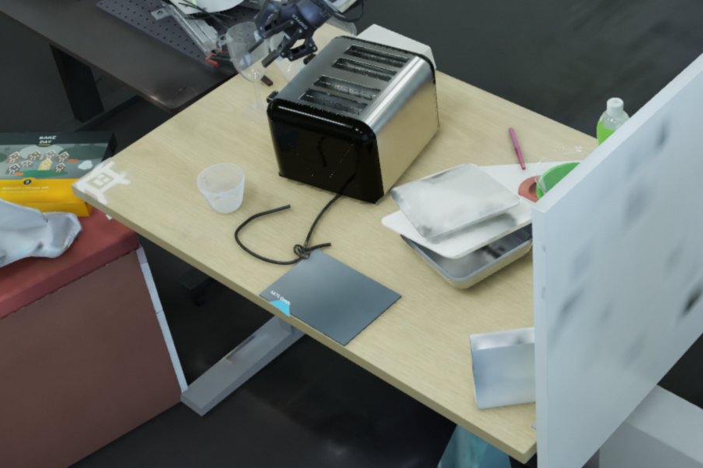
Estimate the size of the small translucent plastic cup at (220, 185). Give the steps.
Physical span ~ 10.0 cm
Edges: (220, 163), (220, 212)
Span in pixels = 212 - 163 = 49 px
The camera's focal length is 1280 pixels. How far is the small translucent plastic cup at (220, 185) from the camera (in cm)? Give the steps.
Depth = focal length * physical span / span in pixels = 1280 * 10.0 / 49 = 261.2 cm
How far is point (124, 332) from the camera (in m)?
2.91
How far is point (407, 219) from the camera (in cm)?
233.1
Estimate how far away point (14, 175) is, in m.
2.86
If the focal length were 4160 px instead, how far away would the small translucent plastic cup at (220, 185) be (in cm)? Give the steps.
Depth = focal length * physical span / span in pixels = 4160 * 10.0 / 49 = 849.0 cm
